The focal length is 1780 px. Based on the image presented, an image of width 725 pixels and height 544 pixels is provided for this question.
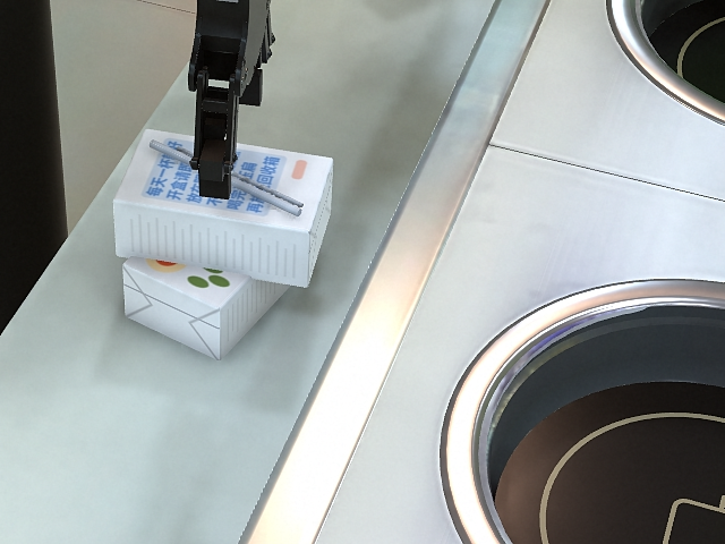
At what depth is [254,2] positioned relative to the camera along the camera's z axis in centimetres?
84.7

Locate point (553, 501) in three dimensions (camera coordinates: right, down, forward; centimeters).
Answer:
(8.4, 10.1, 78.8)

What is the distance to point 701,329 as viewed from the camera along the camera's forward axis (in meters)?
0.829

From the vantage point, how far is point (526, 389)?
2.630 feet

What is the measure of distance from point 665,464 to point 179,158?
0.306 m

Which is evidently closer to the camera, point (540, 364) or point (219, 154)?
point (540, 364)

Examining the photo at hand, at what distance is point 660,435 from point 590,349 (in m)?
0.051

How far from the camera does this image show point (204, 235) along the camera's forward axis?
921 mm

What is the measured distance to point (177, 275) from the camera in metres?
0.931

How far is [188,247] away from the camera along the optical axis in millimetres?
929

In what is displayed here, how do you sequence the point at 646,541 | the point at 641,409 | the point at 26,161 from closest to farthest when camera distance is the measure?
the point at 646,541
the point at 641,409
the point at 26,161

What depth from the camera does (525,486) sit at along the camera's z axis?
793 millimetres

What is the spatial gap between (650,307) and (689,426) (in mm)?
58

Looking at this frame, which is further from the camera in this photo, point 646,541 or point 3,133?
point 3,133

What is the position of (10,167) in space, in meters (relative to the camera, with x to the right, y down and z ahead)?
(-0.243, -0.072, 1.231)

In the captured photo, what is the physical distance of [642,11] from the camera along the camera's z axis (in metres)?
1.014

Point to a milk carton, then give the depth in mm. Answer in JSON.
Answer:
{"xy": [275, 224], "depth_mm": 908}

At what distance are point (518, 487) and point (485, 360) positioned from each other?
0.192 feet
